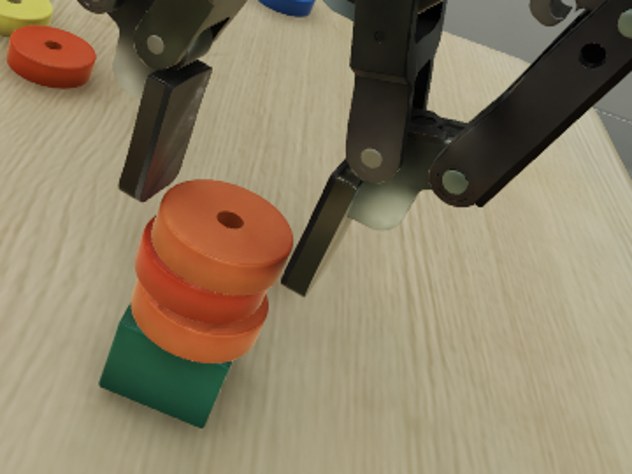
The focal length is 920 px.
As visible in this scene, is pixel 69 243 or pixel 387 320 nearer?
pixel 69 243

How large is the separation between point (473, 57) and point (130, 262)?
0.349m

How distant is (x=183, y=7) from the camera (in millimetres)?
204

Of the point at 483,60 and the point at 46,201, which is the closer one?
the point at 46,201

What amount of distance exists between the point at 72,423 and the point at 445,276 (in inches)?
6.74

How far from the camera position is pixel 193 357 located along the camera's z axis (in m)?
0.238

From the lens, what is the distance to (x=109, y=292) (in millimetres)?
286

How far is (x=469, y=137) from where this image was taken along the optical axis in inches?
7.55

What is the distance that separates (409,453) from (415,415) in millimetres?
17

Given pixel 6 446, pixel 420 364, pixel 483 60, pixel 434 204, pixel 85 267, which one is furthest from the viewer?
pixel 483 60

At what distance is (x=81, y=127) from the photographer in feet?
1.166

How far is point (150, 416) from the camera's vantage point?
0.830ft

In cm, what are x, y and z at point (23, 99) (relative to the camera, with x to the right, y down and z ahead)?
(-11.6, -5.4, 35.6)

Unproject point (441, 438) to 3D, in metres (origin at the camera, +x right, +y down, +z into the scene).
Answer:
(0.038, 0.062, 0.290)

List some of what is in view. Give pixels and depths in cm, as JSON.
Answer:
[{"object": "green cube", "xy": [150, 364], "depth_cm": 24.7}, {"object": "orange disc", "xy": [243, 250], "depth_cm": 23.0}]

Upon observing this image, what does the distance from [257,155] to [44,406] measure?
0.563 feet

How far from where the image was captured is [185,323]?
233 millimetres

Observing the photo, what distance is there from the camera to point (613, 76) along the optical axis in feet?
0.577
